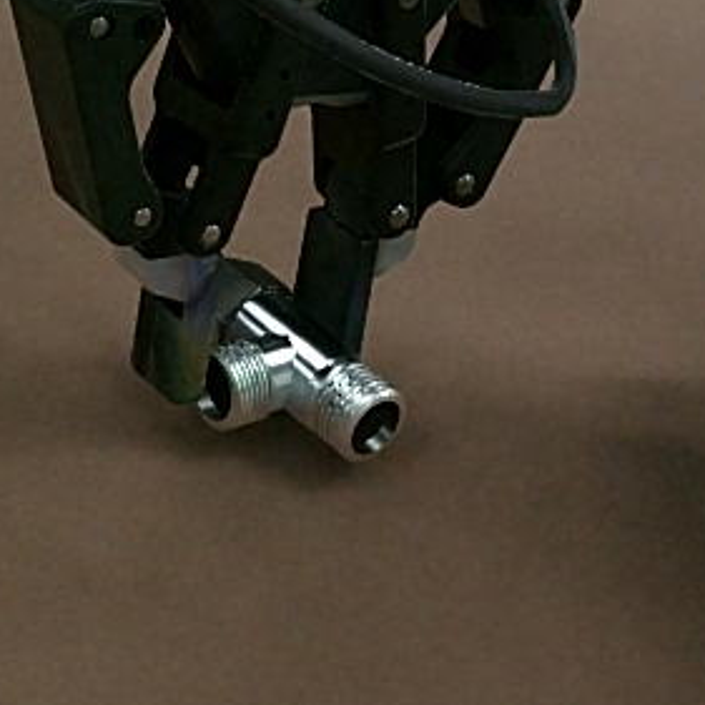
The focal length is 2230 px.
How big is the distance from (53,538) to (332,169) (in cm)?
11.5

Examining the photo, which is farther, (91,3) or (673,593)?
(673,593)

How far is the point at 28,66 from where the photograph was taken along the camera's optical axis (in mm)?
463

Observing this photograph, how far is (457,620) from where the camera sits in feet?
1.546

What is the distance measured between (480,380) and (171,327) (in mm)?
102

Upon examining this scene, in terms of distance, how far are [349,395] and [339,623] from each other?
0.203 ft

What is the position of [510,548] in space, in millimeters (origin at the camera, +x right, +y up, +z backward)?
(35, -43, -501)

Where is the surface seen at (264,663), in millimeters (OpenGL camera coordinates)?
(-17, -61, -444)

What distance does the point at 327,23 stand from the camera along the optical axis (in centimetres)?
39.4

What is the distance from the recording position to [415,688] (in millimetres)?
447

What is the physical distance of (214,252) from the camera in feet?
1.592

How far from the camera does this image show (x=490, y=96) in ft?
1.404

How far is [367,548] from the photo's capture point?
0.489m

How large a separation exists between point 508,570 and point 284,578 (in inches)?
2.06

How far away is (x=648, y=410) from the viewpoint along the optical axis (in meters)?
0.575

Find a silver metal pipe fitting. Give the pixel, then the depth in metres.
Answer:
[294,372], 0.511 metres
